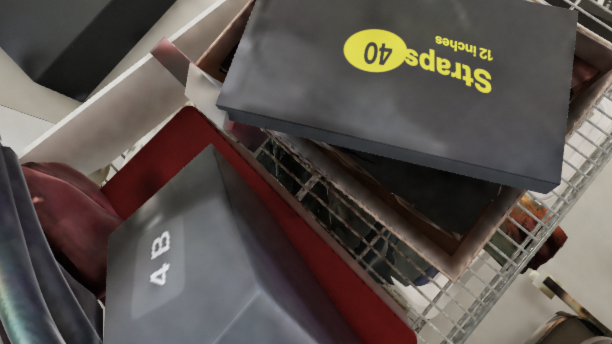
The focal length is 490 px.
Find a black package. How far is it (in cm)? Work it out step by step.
Location: (374, 30)
Opposite edges: (241, 38), (568, 103)
Size in the image = √((568 - 241)² + (103 - 38)²) = 333 px
Actual size ≈ 26.4 cm
Distance = focal length · actual size / size in the image = 490 · 26.4 / 333 = 38.8 cm
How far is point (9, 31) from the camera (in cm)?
139.2
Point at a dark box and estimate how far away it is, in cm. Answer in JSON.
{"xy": [203, 292], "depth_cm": 31.4}
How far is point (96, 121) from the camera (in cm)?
49.8
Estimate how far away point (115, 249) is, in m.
0.392
